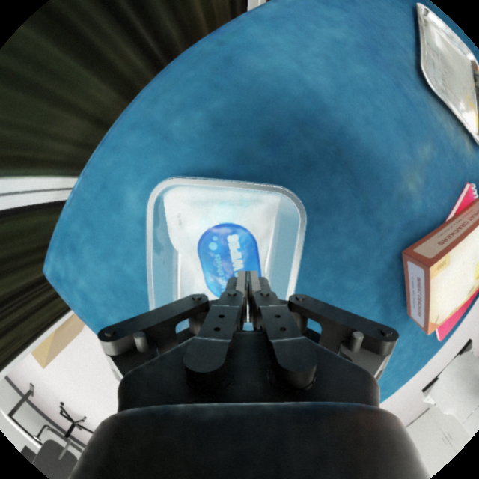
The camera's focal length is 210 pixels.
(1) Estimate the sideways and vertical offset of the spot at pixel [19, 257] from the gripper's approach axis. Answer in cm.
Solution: 39.8 left, then 1.4 down
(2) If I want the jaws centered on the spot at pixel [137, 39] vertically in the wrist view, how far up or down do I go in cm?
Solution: 29.4 up
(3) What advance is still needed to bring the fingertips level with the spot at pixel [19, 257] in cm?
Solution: 6.6
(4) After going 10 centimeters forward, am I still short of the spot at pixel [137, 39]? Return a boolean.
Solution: false
